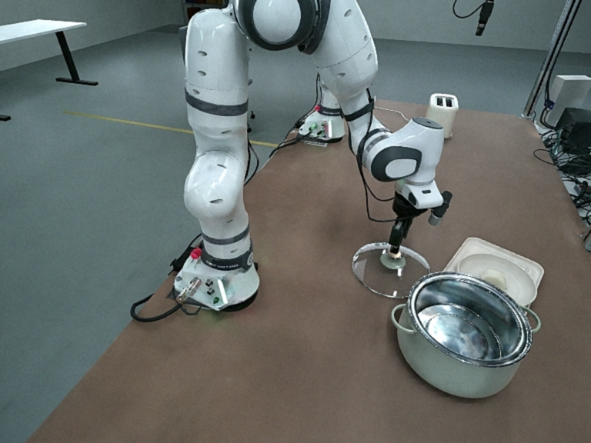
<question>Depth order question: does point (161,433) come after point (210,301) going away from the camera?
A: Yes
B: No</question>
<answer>B</answer>
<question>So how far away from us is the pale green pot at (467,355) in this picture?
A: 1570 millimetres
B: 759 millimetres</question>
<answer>B</answer>
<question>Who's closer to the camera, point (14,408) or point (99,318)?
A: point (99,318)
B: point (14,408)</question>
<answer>B</answer>
